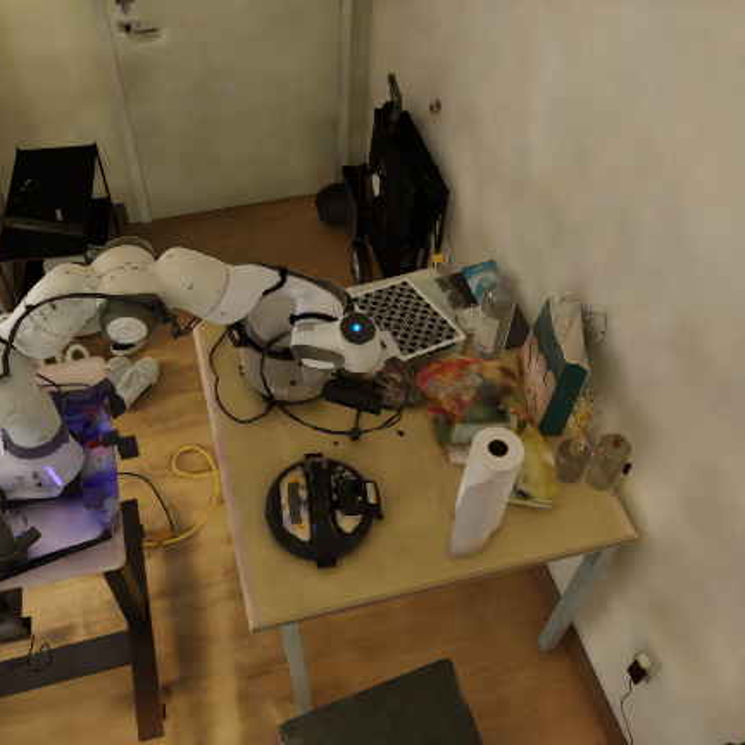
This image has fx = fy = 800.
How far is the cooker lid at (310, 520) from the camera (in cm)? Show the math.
Actual size ~ 25.5 cm
Opposite edges: (285, 551), (354, 467)
Size in the image = sqrt((354 - 285)**2 + (551 - 467)**2) = 109 px
Depth = focal length * actual size / size in the image = 800 * 25.5 / 109 = 187.2 cm
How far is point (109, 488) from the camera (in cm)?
181.8
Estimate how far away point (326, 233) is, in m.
3.602
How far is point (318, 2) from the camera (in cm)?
306.1
